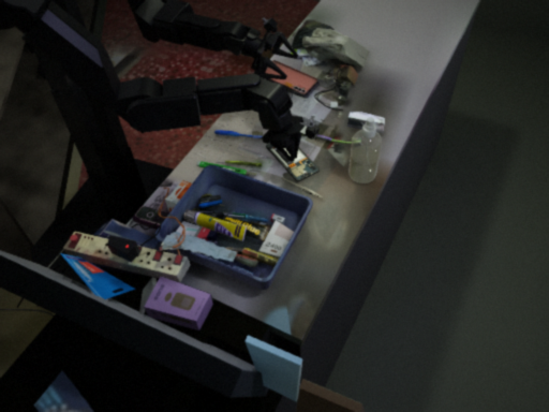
Q1. From this vantage point, how far off is the blue tray @ (263,201)?
A1. 1.304 m

Q2. From this vantage point, how far off is the cream power strip @ (95,246)?
A2. 1.163 m

Q3. From this vantage point, how far off is point (117,276)?
A3. 1.187 m

Q4. From this vantage point, how far off is point (78,132)?
A4. 1.547 m

Q5. From this vantage point, how far off is the flat blue package @ (102,280)?
A5. 1.090 m

Q6. From this vantage point, how far off is the clear bottle @ (360,147)?
A6. 1.239 m

